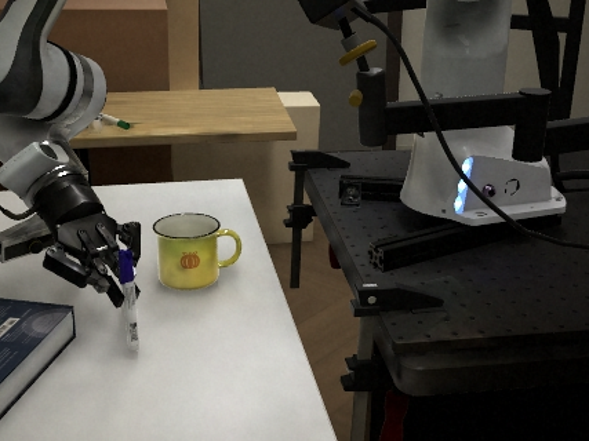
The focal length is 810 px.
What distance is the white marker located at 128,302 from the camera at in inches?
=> around 37.9 inches
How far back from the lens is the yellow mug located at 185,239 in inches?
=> around 44.1 inches
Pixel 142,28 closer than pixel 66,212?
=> no
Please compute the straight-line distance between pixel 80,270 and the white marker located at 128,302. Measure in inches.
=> around 2.7 inches
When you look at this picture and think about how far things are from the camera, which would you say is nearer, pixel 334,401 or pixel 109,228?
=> pixel 109,228
